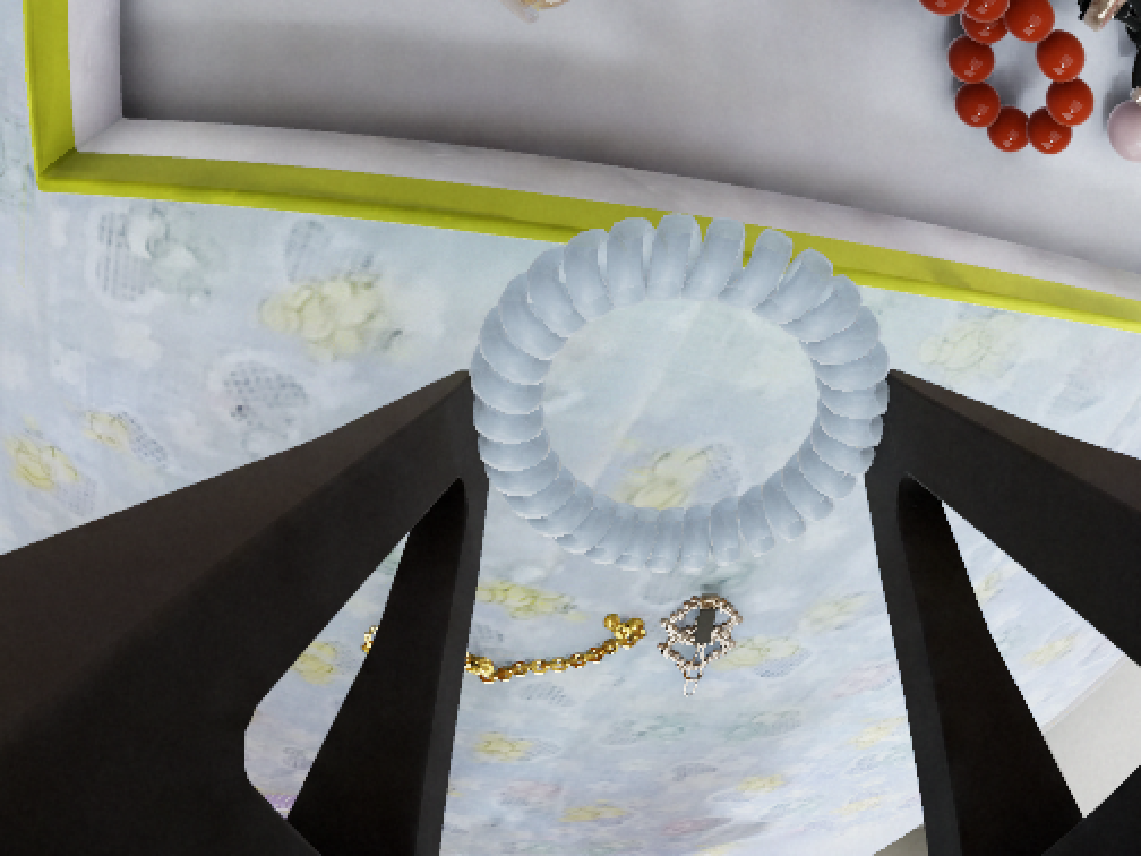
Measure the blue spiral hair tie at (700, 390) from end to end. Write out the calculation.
Real span ≈ 4.9 cm
Edge pixels: (473, 412), (887, 372)
Apparent span = √((887 - 473)² + (412 - 372)²) = 416 px
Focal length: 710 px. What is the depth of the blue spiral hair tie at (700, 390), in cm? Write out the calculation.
Distance = focal length × real span / apparent span = 710 × 4.9 / 416 = 8.4 cm
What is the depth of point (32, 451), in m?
0.16
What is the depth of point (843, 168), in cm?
14.9
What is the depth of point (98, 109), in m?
0.11
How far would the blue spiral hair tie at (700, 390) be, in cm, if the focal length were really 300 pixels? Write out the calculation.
Distance = focal length × real span / apparent span = 300 × 4.9 / 416 = 3.5 cm
